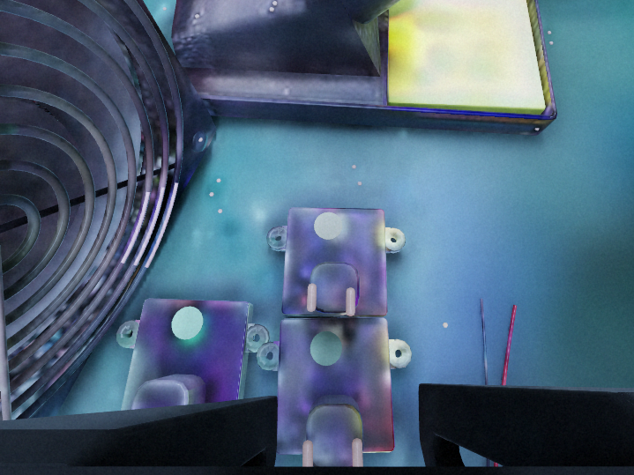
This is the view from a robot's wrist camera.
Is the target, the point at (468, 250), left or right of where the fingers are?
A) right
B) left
A
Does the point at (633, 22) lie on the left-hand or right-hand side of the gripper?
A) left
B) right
B
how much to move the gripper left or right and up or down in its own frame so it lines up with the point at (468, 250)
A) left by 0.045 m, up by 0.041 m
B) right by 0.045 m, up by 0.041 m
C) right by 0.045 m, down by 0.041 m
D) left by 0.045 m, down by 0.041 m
B
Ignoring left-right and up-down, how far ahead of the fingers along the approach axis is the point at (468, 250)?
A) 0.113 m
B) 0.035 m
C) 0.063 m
B
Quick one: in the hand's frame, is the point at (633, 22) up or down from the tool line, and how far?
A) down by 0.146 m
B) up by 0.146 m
B
